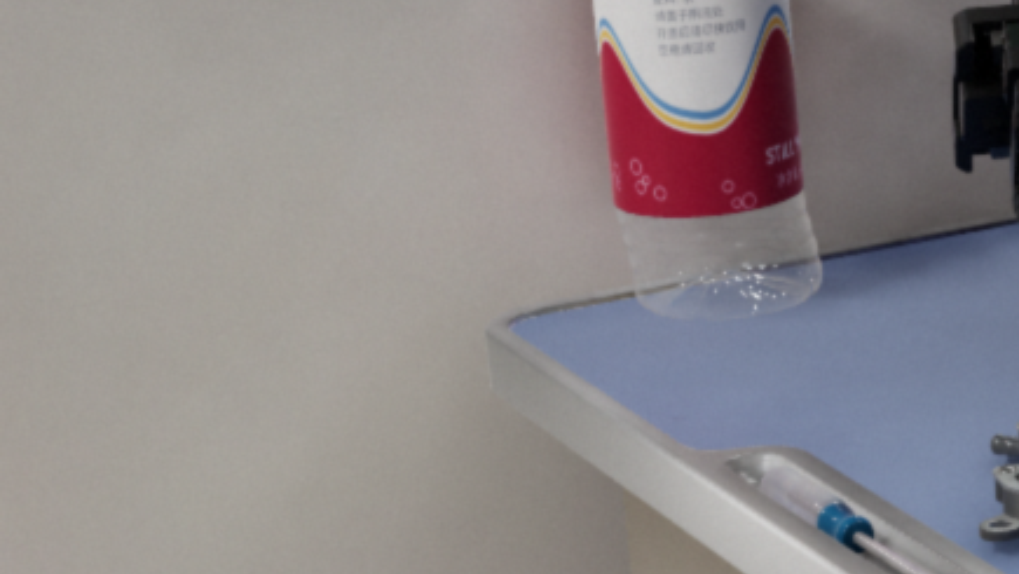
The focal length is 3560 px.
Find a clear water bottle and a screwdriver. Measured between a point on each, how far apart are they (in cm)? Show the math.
Clear water bottle: at (668, 167), depth ≈ 115.6 cm
Screwdriver: at (795, 500), depth ≈ 97.4 cm
Offset across the image ≈ 11.5 cm
Depth offset = 115.6 - 97.4 = 18.2 cm
Total distance = √(offset across the image² + depth offset²) = √(11.5² + 18.2²) = 21.5 cm
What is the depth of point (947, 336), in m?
1.14
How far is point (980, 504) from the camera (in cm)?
97.4
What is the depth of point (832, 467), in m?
1.01
